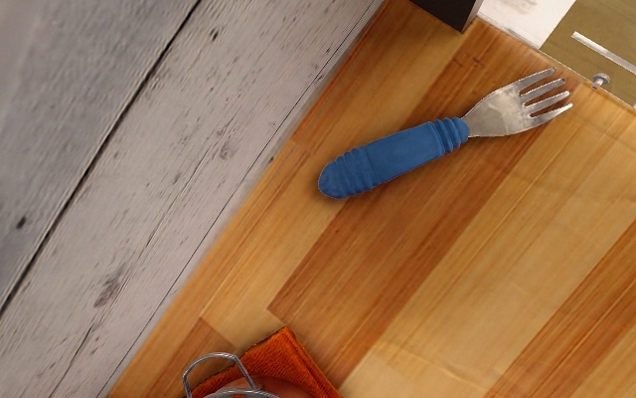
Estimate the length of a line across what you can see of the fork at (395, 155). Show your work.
Real span ≈ 11.6 cm
Edges: (318, 187), (524, 104)
Span in the image = √((524 - 318)² + (187 - 104)²) = 222 px
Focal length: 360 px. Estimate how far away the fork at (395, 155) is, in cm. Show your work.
Depth = focal length · real span / span in the image = 360 · 11.6 / 222 = 18.8 cm
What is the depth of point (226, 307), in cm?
21.6
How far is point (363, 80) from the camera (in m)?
0.202
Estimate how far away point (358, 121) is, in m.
0.203
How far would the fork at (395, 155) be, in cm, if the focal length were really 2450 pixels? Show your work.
Depth = focal length · real span / span in the image = 2450 · 11.6 / 222 = 128.0 cm
